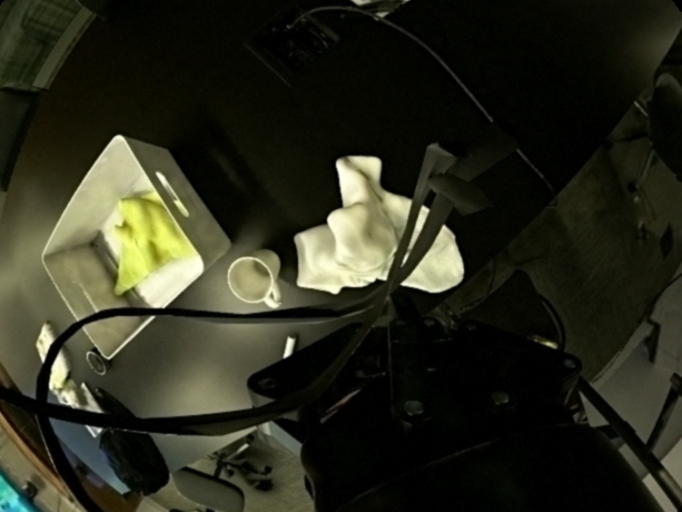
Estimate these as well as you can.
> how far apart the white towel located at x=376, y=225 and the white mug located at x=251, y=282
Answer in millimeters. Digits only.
257
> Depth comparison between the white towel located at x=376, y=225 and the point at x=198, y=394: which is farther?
point at x=198, y=394
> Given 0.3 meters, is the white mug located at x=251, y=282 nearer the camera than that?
No.
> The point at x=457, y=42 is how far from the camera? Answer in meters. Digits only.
0.457
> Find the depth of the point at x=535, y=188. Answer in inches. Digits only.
20.7
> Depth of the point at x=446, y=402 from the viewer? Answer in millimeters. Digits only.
77
